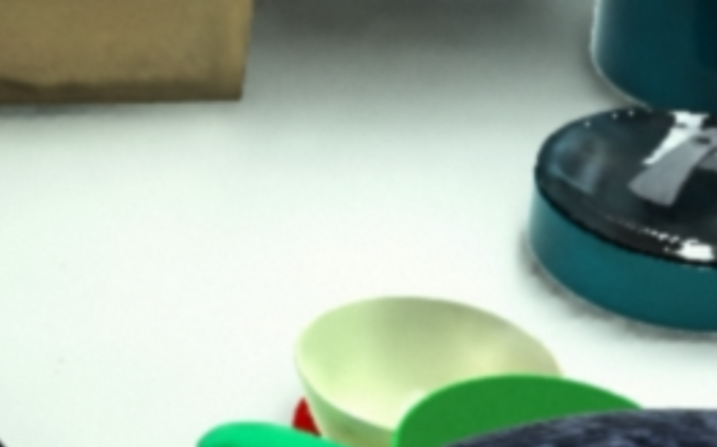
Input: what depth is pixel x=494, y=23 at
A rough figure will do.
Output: 40 inches
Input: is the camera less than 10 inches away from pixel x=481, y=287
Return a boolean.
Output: false
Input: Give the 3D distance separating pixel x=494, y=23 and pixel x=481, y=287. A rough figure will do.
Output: 9 inches
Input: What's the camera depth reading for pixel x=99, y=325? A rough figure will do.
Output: 30 inches
